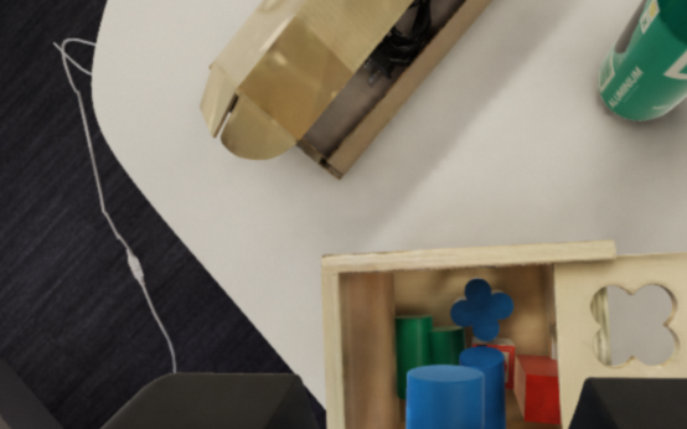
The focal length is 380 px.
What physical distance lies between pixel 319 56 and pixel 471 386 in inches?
7.78

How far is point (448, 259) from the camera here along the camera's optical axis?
0.165m

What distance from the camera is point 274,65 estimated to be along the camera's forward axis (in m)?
0.240

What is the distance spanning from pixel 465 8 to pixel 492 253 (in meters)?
0.219

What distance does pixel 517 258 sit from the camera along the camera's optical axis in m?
0.154

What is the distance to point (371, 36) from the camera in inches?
9.31

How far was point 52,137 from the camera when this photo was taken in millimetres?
1522

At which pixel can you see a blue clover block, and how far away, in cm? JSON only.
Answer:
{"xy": [478, 294], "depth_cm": 23.7}

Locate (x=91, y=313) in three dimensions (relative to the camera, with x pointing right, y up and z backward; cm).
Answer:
(-71.7, -33.1, -138.1)

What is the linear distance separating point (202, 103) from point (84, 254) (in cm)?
128.7

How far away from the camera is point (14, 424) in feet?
4.240

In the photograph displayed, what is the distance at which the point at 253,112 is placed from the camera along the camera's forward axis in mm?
245

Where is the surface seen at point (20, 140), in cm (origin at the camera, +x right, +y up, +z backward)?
(-95.2, 20.3, -156.2)

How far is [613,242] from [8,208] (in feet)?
5.870

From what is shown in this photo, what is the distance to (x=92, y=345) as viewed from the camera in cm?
136.3
